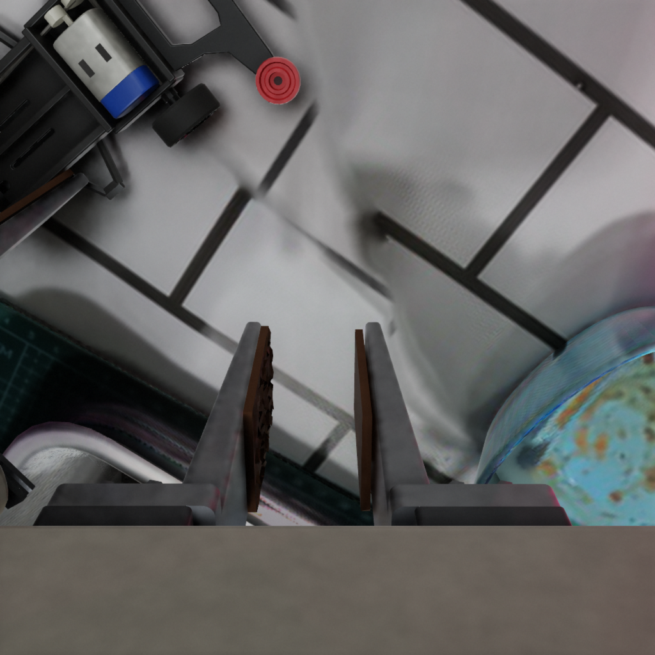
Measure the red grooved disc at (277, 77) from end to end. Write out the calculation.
True span ≈ 1.3 cm
Edges: (277, 57), (277, 104)
Apparent span = 104 - 57 = 47 px
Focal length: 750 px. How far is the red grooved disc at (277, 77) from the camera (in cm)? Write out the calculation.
Depth = focal length * true span / apparent span = 750 * 1.3 / 47 = 20.7 cm
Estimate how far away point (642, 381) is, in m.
0.26
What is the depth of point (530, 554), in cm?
10.0
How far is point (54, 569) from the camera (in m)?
0.10
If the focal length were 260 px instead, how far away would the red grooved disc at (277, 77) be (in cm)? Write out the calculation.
Depth = focal length * true span / apparent span = 260 * 1.3 / 47 = 7.2 cm
